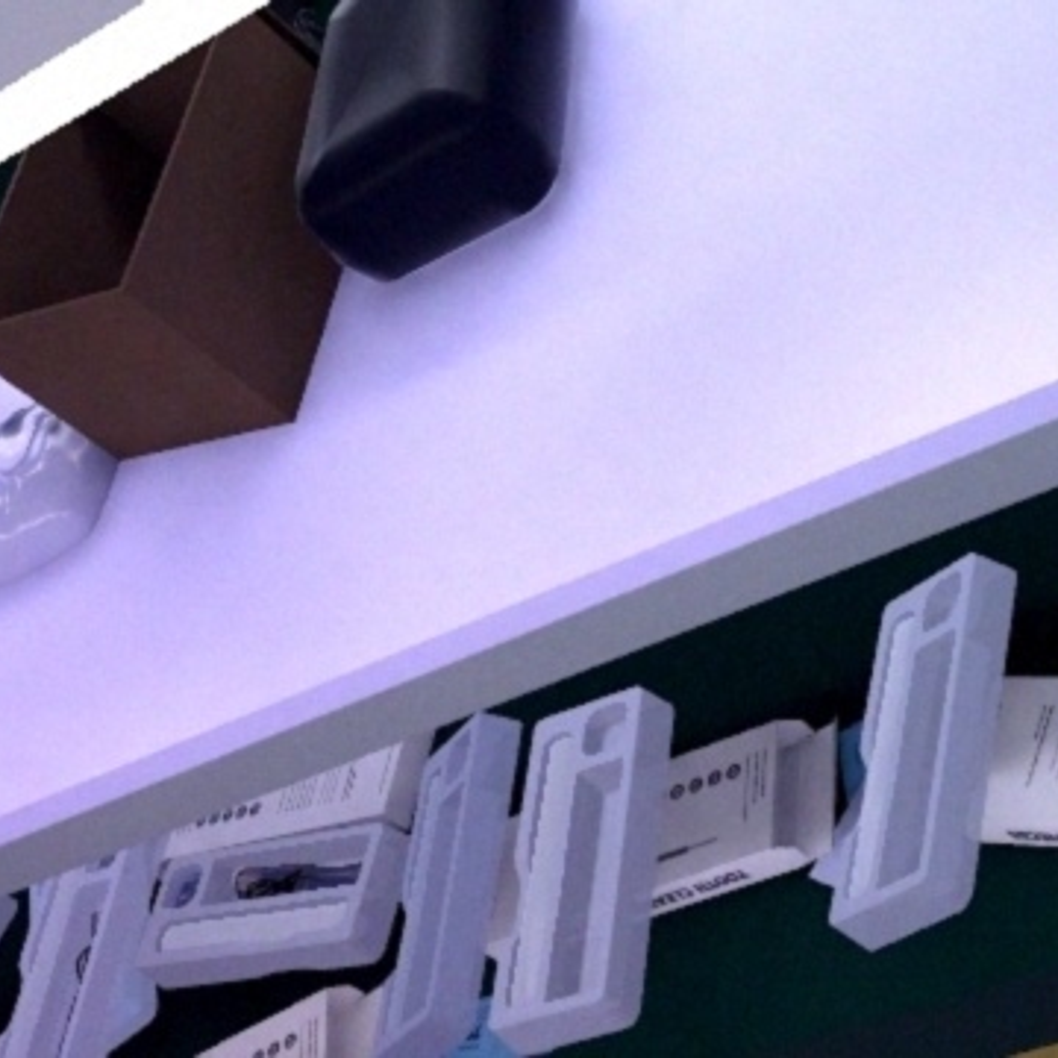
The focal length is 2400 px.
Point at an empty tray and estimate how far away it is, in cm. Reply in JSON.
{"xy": [941, 794], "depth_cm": 138.4}
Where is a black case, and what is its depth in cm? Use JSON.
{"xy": [451, 113], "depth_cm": 117.5}
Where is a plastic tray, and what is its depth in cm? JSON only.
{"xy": [454, 933], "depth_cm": 157.7}
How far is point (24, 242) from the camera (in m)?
1.315
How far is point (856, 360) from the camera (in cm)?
101.6
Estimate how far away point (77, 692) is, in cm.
123.8
